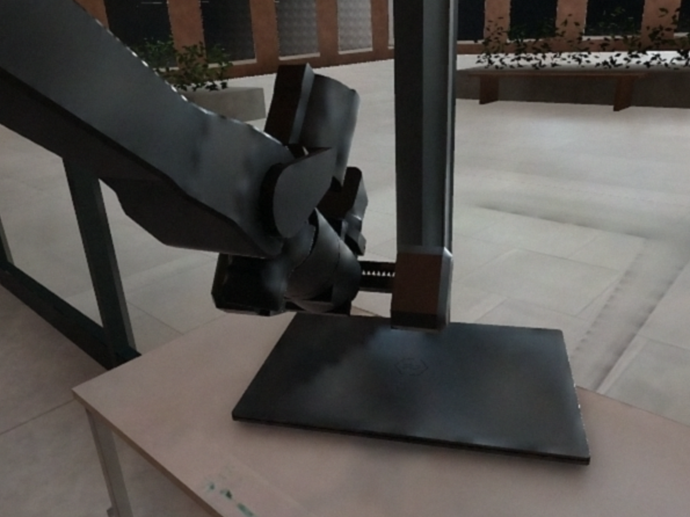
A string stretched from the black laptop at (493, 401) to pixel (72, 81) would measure 559 millimeters.
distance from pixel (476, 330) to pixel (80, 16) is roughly 672 millimeters
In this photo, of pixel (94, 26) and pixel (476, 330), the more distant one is pixel (476, 330).
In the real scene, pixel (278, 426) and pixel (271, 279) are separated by 359 millimeters, point to point.
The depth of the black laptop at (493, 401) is 623 millimeters.
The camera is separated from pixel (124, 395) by 704 millimeters.
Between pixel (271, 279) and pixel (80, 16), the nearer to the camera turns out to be pixel (80, 16).
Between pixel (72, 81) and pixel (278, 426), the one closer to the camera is pixel (72, 81).
